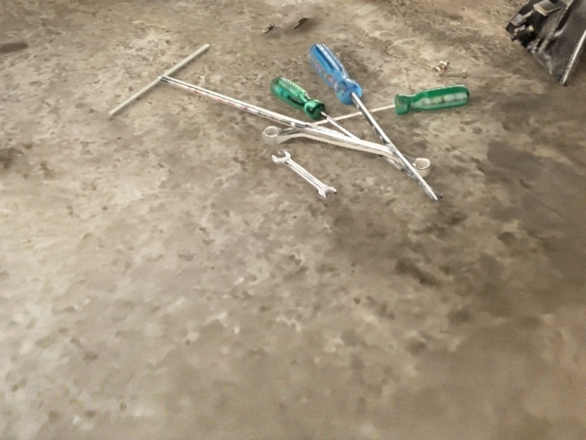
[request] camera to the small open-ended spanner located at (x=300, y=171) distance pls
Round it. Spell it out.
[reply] Four feet
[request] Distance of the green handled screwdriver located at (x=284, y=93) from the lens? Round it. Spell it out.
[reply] Four feet
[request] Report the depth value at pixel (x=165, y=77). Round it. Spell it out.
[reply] Four feet
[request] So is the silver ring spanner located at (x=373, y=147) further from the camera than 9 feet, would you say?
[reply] No
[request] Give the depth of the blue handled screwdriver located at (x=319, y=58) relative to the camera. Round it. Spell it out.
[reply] Four feet
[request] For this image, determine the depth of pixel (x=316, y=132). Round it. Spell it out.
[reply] Four feet
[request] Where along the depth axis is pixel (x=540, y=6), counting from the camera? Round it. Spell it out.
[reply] Four feet
